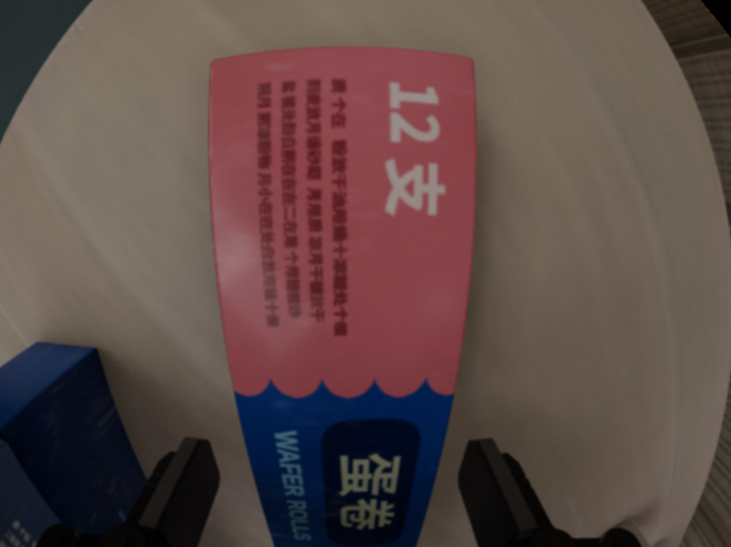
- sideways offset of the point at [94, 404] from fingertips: left 0.11 metres
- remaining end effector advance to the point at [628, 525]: 0.02 metres
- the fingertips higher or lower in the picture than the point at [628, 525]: higher
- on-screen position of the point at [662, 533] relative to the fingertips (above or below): below
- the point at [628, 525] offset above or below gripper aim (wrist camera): down 0.16 metres
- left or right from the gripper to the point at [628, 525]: right
